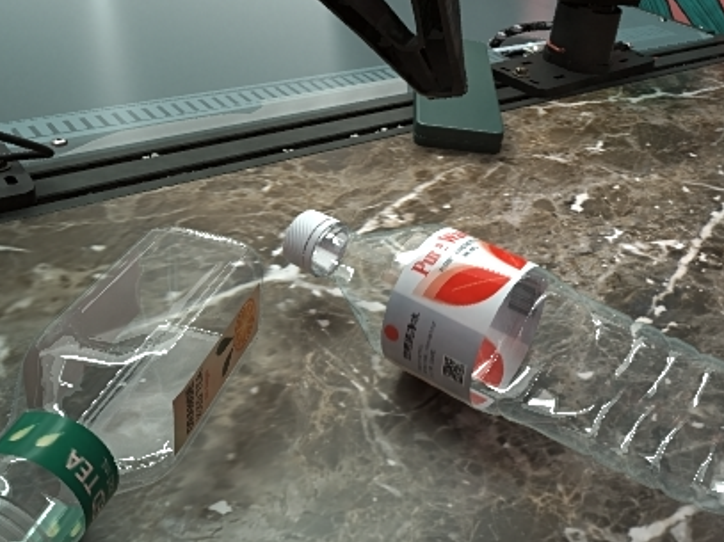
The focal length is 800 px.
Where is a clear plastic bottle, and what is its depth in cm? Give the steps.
Location: (458, 311)
Endpoints: (512, 421), (577, 291)
Size in pixels = √((577 - 512)² + (421 - 291)²) = 145 px
Physical size ≈ 5.9 cm
Depth = focal length × physical size / size in pixels = 800 × 5.9 / 145 = 32.6 cm
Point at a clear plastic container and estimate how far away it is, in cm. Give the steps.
Location: (125, 391)
Endpoints: (35, 336), (194, 438)
Size in pixels = √((194 - 35)² + (438 - 336)²) = 189 px
Physical size ≈ 6.7 cm
Depth = focal length × physical size / size in pixels = 800 × 6.7 / 189 = 28.4 cm
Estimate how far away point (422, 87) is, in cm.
20.3
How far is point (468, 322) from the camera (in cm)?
32.1
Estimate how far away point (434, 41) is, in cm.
19.2
